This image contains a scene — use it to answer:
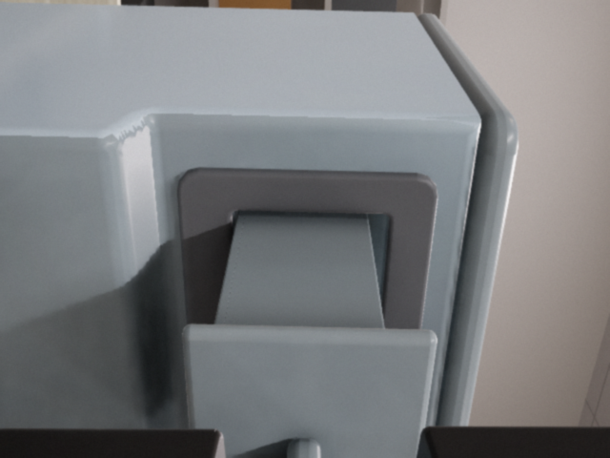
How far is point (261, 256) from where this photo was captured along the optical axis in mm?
169

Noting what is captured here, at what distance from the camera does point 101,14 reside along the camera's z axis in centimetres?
27.4

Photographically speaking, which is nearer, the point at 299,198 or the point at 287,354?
the point at 287,354

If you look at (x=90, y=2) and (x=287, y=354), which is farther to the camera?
(x=90, y=2)

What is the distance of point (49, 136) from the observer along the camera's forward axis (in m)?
0.16

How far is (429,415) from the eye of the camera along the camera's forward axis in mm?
221

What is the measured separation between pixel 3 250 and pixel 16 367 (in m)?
0.04

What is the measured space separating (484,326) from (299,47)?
0.11 meters

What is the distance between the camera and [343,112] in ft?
0.58

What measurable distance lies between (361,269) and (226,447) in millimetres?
51

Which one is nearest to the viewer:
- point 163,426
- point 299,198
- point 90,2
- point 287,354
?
point 287,354

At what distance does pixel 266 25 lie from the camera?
264 mm

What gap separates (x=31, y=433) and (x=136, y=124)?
128 mm

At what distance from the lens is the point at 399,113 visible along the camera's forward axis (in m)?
0.18

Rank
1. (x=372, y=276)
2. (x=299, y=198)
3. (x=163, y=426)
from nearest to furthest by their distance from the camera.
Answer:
(x=372, y=276)
(x=299, y=198)
(x=163, y=426)

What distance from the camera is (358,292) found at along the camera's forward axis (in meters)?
0.15

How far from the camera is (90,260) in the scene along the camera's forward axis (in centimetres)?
17.4

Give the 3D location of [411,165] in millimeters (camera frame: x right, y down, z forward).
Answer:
(28, -17, 180)

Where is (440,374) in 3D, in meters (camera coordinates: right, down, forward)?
(0.042, 0.045, 0.214)

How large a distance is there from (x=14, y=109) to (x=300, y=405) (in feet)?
0.34

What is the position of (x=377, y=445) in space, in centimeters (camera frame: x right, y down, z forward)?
(1.5, 4.5, 14.4)

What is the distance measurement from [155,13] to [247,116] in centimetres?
12.7

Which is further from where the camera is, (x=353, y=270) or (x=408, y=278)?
(x=408, y=278)
